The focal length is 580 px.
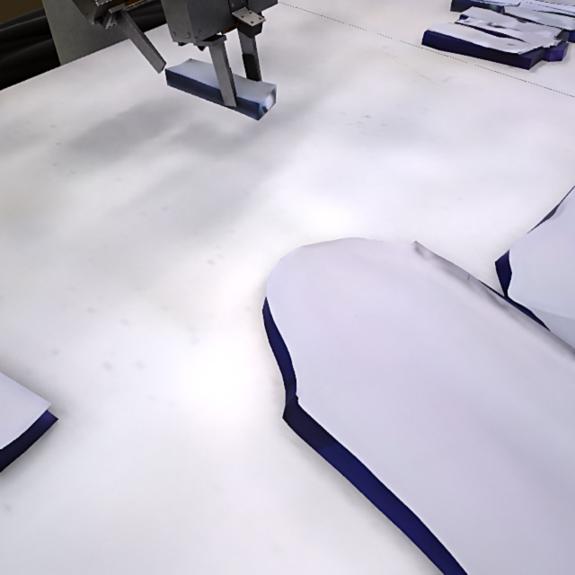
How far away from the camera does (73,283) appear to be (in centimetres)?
67.4

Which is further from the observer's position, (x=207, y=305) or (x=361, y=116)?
(x=361, y=116)

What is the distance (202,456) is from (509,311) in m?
0.345

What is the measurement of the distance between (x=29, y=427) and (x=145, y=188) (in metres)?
0.393

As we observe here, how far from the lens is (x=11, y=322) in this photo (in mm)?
633

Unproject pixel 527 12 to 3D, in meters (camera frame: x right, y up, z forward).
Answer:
(0.490, 0.561, 1.176)

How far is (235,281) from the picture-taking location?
675 mm

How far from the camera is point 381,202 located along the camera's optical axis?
77.8 cm

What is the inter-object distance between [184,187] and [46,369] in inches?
12.87

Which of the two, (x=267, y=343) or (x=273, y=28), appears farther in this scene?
(x=273, y=28)

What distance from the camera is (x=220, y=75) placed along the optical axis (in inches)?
30.81

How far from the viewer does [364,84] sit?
39.85 inches

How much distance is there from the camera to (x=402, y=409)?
1.717ft

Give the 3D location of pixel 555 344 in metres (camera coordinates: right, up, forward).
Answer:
(0.266, -0.057, 0.572)

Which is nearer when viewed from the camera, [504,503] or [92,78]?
[504,503]

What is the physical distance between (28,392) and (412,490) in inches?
14.04

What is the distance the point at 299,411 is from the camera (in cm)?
53.4
